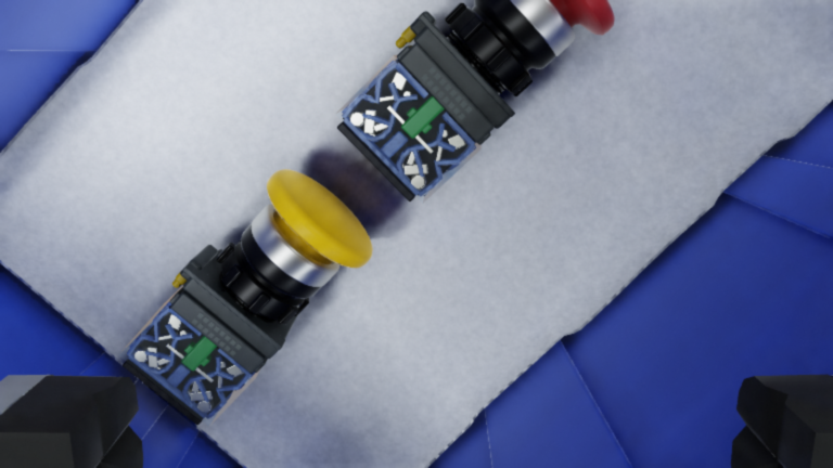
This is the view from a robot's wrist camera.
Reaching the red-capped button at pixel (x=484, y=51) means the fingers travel one inch right, two inches up and five inches forward.
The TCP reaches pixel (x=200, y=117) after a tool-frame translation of three inches left, one inch up and six inches forward.
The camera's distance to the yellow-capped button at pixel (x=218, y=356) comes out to nine inches.
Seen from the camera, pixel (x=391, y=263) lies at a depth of nine inches.
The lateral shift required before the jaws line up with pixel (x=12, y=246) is five inches left.
